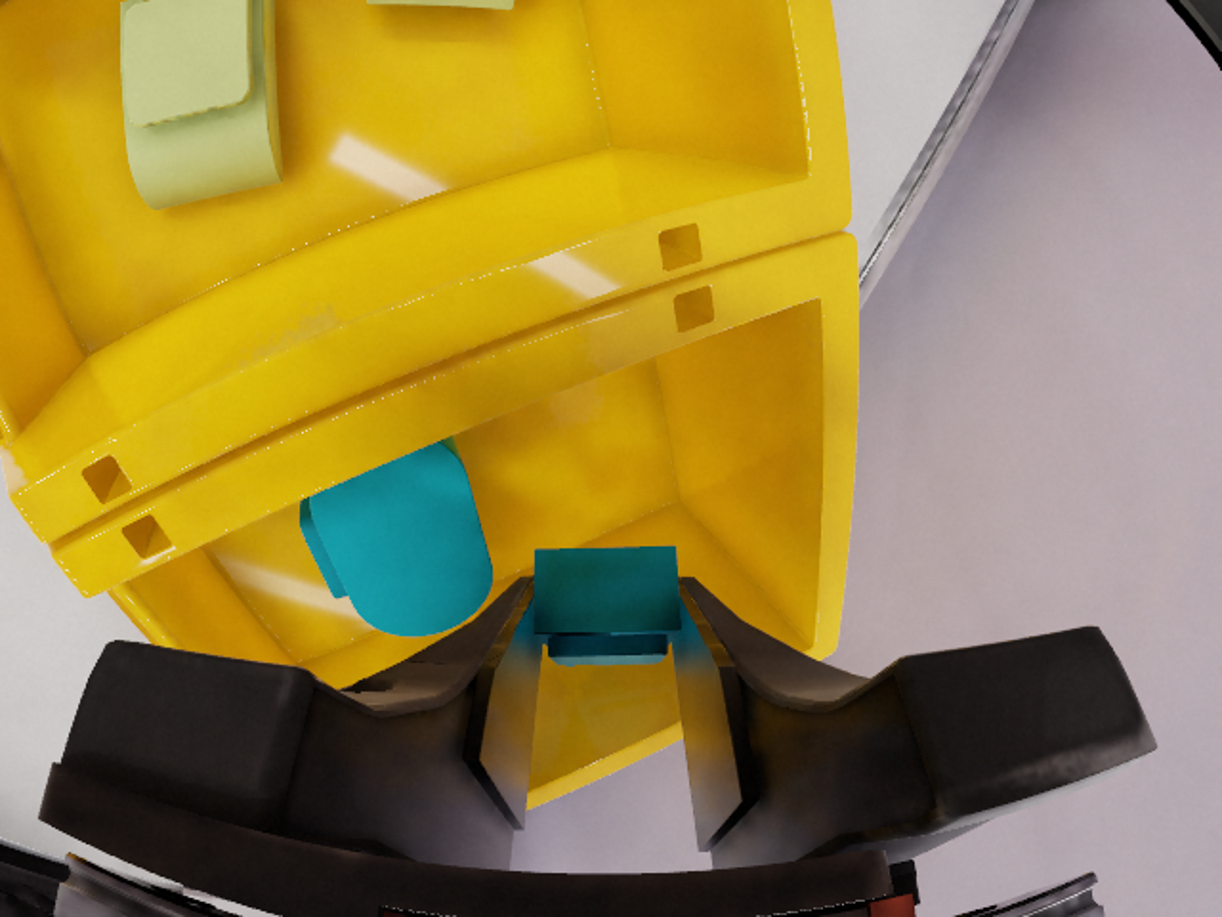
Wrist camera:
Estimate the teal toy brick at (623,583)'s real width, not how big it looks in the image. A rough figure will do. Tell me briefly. The teal toy brick at (623,583): about 3 cm.
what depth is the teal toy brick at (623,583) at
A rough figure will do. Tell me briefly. About 13 cm.
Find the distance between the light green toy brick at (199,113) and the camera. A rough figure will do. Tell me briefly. Somewhere near 9 cm.
